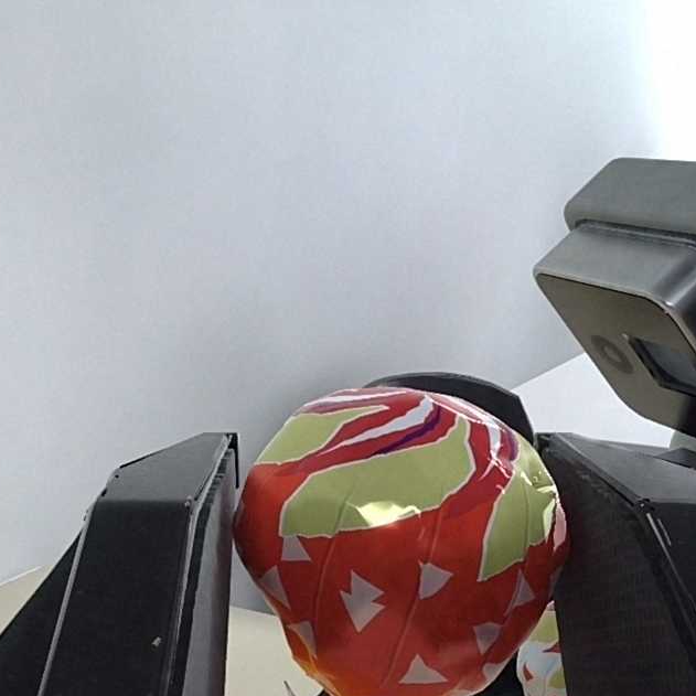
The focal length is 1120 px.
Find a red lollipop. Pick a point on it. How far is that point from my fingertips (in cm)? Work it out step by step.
Where the fingertips would meet: at (387, 457), depth ~ 10.8 cm
Red lollipop: at (351, 522), depth ~ 8.2 cm
Ahead = object depth - fingertip depth = 8.2 - 10.8 = -2.6 cm
Right of the fingertips ~ -0.5 cm
Down from the fingertips ~ 0.4 cm
Distance = sqrt(ahead**2 + right**2 + down**2) = sqrt((-2.6)**2 + (-0.5)**2 + 0.4**2) = 2.7 cm
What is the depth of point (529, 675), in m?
0.14
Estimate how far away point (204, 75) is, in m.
1.09
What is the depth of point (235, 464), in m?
0.11
